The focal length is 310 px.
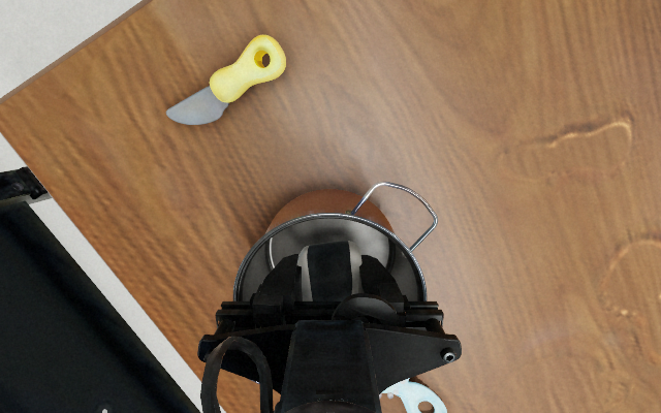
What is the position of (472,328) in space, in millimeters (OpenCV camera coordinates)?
(108, 93, 235)

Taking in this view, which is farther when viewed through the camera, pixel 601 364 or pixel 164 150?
pixel 601 364

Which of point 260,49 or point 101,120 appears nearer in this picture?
point 260,49

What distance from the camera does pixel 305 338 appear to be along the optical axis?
0.362ft

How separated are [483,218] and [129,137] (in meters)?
0.240

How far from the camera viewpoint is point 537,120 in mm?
194

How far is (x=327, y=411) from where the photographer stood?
0.241ft

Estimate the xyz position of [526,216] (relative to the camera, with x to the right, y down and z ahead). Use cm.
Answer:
(13.4, 0.7, 21.1)

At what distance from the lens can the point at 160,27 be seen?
0.181 metres

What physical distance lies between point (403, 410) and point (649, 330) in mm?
199

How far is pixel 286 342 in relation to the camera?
0.118m

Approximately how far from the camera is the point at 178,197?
0.208 meters

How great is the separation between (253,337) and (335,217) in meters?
0.060

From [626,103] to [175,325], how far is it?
1.124 feet

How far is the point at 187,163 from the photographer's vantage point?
0.662 ft

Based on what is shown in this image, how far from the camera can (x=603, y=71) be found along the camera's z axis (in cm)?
18.7
